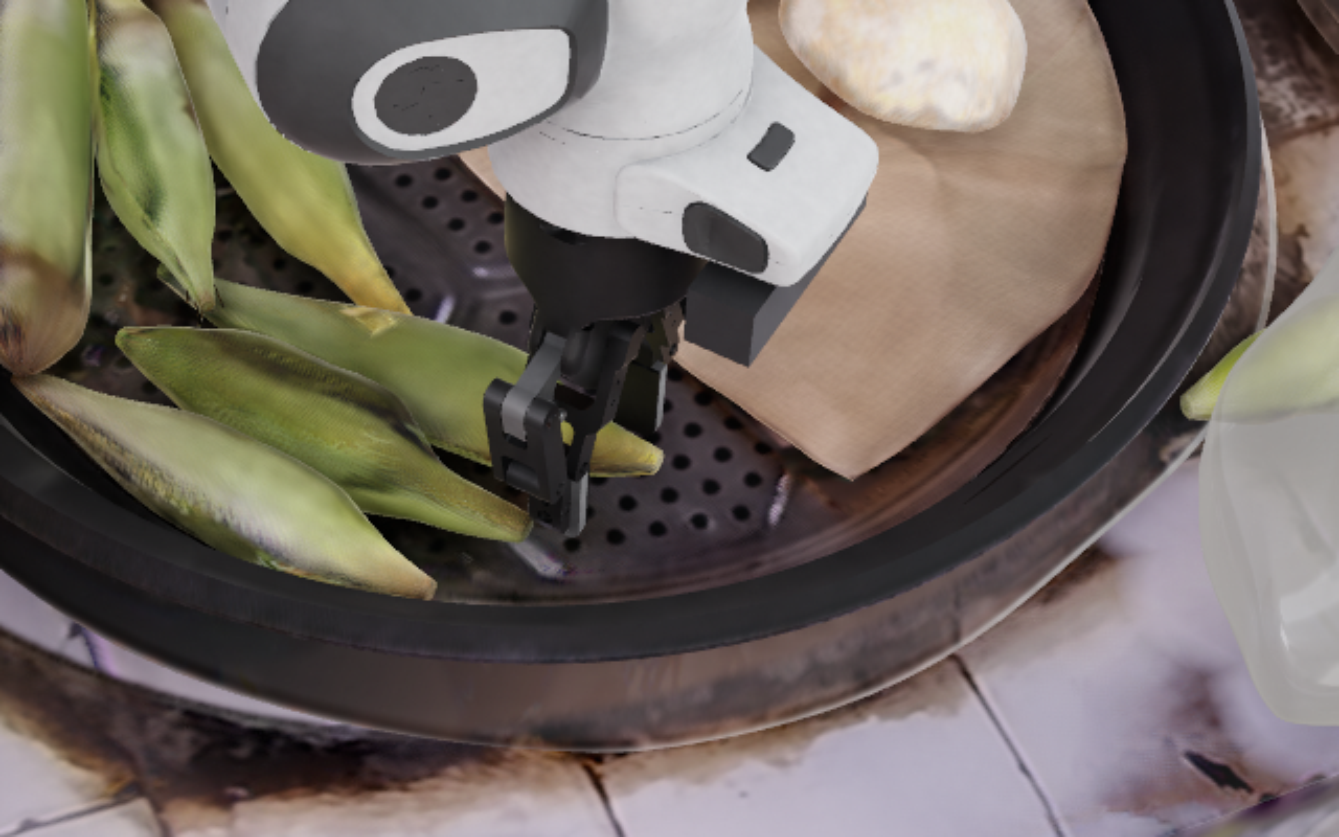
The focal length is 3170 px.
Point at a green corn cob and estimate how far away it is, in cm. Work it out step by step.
Pixel: (287, 499)
Edges: (197, 537), (248, 435)
Span in the image = √((248 - 197)² + (537 - 435)²) = 114 px
Actual span ≈ 4.3 cm
Distance = focal length × actual span / span in the image = 3170 × 4.3 / 114 = 119.6 cm
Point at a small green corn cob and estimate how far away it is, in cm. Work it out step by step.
Pixel: (210, 371)
Edges: (158, 326), (527, 536)
Span in the image = √((527 - 158)² + (536 - 326)²) = 425 px
Actual span ≈ 17.1 cm
Distance = focal length × actual span / span in the image = 3170 × 17.1 / 425 = 127.5 cm
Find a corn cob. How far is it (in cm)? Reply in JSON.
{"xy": [1208, 394], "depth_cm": 122.9}
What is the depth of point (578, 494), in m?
1.181
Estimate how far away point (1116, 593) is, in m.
1.223
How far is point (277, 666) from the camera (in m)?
1.166
